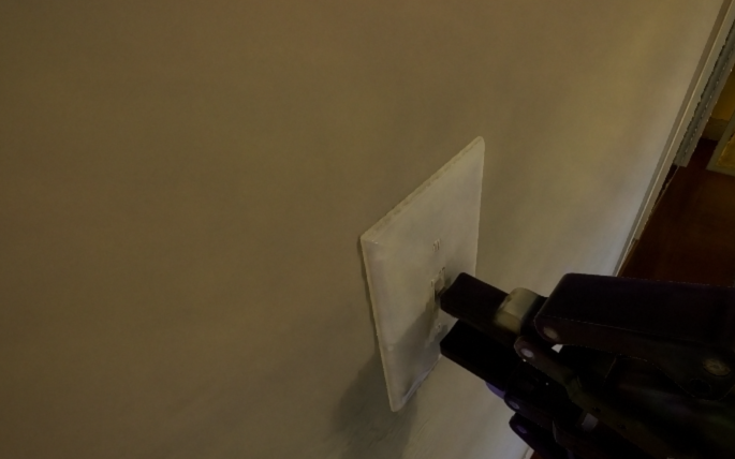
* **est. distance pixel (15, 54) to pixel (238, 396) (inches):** 4
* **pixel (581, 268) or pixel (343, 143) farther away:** pixel (581, 268)
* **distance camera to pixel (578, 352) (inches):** 6
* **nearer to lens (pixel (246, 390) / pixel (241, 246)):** pixel (241, 246)
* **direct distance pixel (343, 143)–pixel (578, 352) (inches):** 5
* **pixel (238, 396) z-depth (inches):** 5
